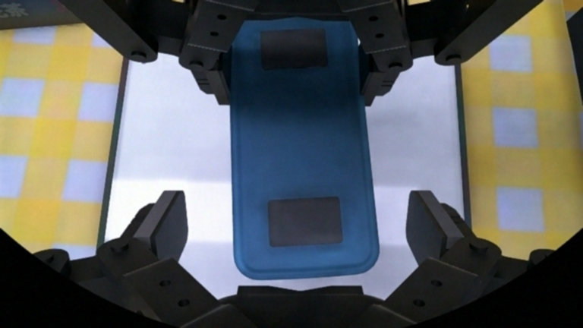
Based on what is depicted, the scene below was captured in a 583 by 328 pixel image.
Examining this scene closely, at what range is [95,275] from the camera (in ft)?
0.387

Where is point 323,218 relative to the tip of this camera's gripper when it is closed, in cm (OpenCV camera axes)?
(1.0, 0.4, -0.6)

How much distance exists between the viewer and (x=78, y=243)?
0.887 ft

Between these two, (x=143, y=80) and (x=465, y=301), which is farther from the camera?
(x=143, y=80)

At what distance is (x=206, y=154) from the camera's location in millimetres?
279

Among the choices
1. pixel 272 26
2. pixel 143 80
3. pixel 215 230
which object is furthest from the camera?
pixel 143 80

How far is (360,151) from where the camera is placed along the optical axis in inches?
6.84

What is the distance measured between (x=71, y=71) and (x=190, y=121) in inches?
3.68

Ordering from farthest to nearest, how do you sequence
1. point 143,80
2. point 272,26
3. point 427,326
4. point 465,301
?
1. point 143,80
2. point 272,26
3. point 465,301
4. point 427,326

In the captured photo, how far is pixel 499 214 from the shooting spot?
0.275 meters

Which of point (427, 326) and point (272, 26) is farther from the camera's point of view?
point (272, 26)

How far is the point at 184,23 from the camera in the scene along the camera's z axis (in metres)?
0.147

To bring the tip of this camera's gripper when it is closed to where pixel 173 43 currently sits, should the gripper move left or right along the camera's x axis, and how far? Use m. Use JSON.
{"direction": "left", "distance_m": 0.042}

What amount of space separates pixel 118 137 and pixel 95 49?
7.0 cm

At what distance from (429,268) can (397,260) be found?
6.55 inches

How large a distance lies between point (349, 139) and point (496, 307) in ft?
0.527

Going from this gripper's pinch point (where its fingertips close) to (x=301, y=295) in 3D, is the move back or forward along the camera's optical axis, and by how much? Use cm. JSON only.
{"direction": "back", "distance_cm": 6.9}

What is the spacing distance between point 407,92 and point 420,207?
15.7 cm

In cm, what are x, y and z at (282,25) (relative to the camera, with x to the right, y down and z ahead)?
(-0.4, -6.0, 18.7)

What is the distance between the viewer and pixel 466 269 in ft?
0.366

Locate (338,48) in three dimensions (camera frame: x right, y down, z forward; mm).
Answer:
(20, -49, 185)

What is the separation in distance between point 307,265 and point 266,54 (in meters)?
0.088

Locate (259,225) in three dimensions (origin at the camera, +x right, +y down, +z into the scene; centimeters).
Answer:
(-1.2, 2.4, 16.7)

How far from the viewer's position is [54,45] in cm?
30.3

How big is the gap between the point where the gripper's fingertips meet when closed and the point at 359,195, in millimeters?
25

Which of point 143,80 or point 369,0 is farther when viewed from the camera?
point 143,80

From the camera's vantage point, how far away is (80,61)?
300 millimetres
